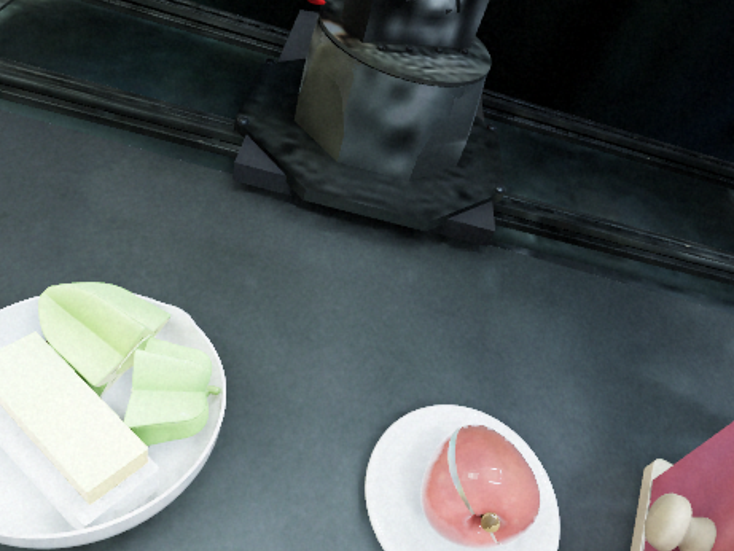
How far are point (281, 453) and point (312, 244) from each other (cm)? Around 15.1 centimeters.
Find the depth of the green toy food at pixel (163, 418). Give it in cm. Around 23.8 centimeters.
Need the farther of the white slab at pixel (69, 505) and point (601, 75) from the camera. Point (601, 75).
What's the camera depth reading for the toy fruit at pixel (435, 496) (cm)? Around 24.4 centimeters.
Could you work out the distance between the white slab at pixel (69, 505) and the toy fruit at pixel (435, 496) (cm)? Around 14.4 centimeters.
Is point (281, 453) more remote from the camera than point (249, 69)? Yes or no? No.
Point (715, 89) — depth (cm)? Around 55.0 centimeters.
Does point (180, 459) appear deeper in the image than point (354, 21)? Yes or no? No.
